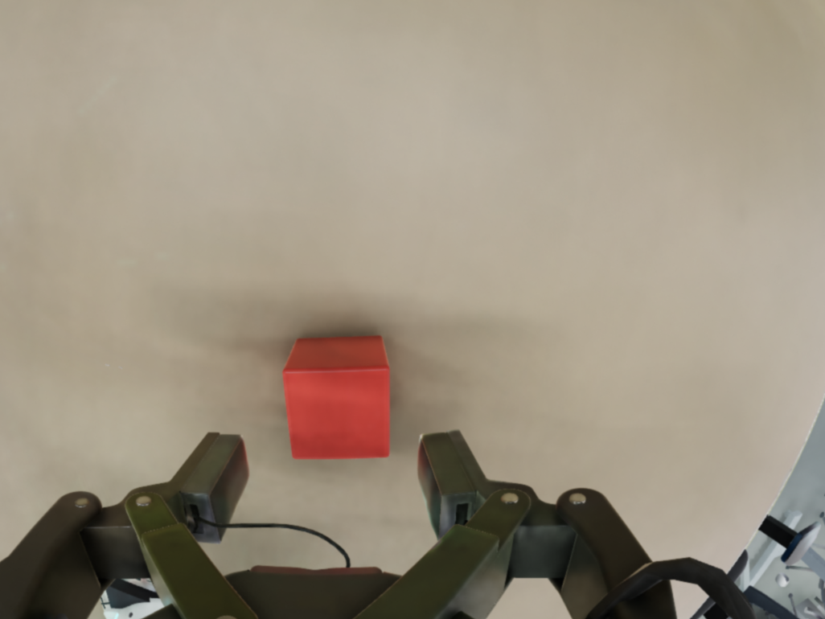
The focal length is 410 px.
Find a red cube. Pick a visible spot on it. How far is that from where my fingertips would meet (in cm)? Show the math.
Where the fingertips would meet: pixel (333, 445), depth ~ 16.5 cm
Red cube: pixel (344, 418), depth ~ 18.7 cm
Ahead = object depth - fingertip depth = 18.7 - 16.5 = 2.2 cm
Right of the fingertips ~ 0.4 cm
Down from the fingertips ~ -0.5 cm
Straight-line distance = sqrt(ahead**2 + right**2 + down**2) = sqrt(2.2**2 + 0.4**2 + (-0.5)**2) = 2.3 cm
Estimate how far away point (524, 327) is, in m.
0.232
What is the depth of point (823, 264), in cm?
22.9
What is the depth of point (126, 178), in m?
0.212
